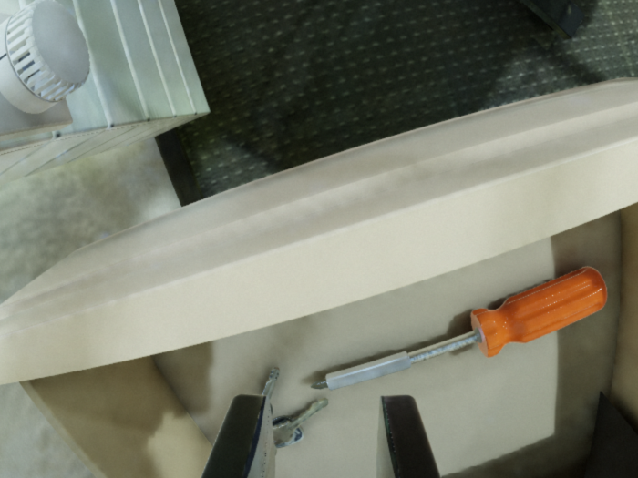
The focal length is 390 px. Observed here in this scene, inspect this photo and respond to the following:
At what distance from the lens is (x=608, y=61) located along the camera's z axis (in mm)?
645

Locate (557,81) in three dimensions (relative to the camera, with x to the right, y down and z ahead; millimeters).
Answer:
(494, -329, 669)

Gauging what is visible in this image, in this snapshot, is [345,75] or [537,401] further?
[345,75]

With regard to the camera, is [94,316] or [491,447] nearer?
[94,316]

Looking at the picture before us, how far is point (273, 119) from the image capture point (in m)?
0.706

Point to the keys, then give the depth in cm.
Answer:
(282, 437), 24.2 cm

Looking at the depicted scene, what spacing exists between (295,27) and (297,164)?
260 millimetres

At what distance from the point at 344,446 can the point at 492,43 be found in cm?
73.4

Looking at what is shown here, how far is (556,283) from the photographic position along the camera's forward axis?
0.203m

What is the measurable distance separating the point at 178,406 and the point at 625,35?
41.57 inches

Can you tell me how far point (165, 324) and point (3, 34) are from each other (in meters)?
0.177

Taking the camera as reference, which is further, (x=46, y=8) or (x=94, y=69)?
(x=94, y=69)

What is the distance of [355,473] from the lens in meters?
0.271

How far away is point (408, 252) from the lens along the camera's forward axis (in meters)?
0.089

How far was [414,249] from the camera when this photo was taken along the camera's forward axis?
0.088 metres

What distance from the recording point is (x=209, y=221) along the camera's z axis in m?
0.149

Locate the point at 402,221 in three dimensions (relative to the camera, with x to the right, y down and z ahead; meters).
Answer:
(0.019, -0.004, 0.086)

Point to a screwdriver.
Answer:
(557,313)

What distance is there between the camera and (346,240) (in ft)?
0.289
